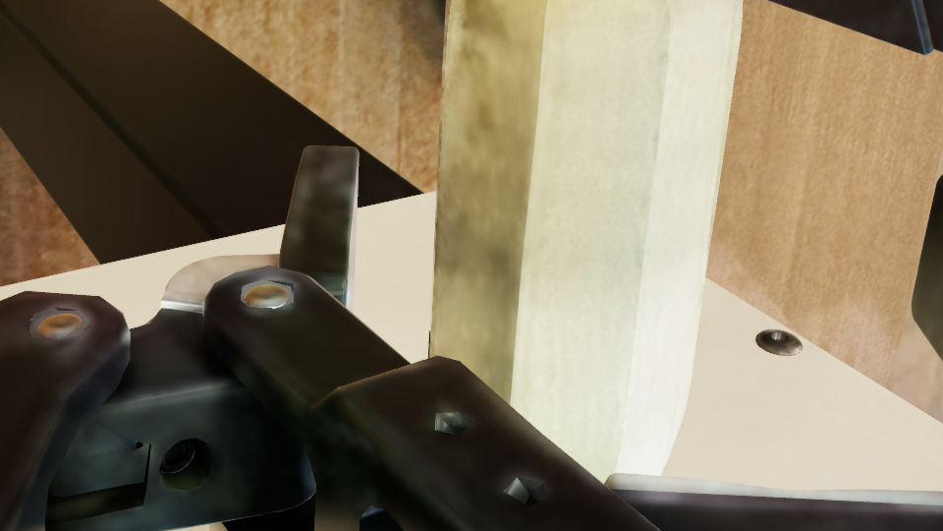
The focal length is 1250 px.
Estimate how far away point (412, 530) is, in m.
0.09
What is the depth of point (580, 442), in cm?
15.8
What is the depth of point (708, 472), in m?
0.33
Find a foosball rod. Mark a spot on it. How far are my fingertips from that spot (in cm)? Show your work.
Where the fingertips would meet: pixel (626, 197), depth ≈ 17.3 cm
Foosball rod: pixel (530, 172), depth ≈ 14.5 cm
Ahead = object depth − fingertip depth = 14.5 − 17.3 = -2.8 cm
Right of the fingertips ≈ -1.7 cm
Down from the fingertips ≈ -0.5 cm
Total distance = √(ahead² + right² + down²) = √((-2.8)² + (-1.7)² + (-0.5)²) = 3.3 cm
